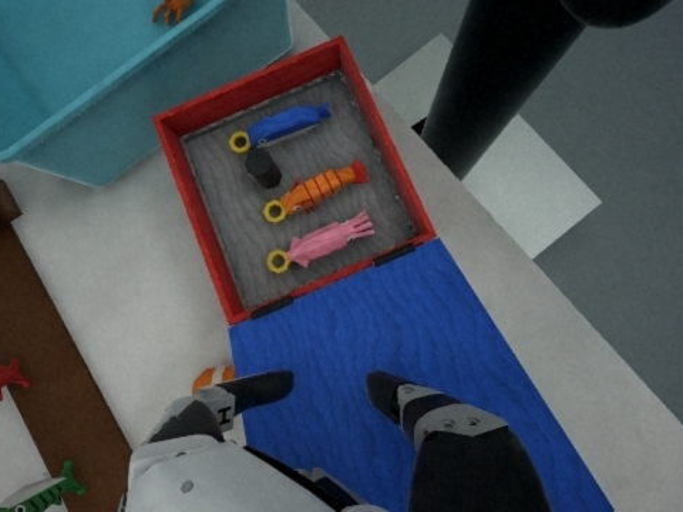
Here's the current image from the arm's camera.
<question>closer one? the spot at (248, 507) / the crab seen at (170, 6)</question>
<answer>the spot at (248, 507)</answer>
<question>At what distance from the camera does the sardine seen at (258, 131) appear (centimeters)?</question>
<answer>about 26.7 centimeters</answer>
<question>Which of the spot at (347, 302) or the prawn seen at (300, 195) is the shorter distance from the camera?</question>
<answer>the spot at (347, 302)</answer>
<question>At what distance from the camera does the mackerel seen at (40, 502) appear (centimeters)?</question>
<answer>about 25.5 centimeters</answer>
<question>From the camera's point of view, is the squid seen at (320, 239) or the spot at (400, 46) farther away?</question>
<answer>the spot at (400, 46)</answer>
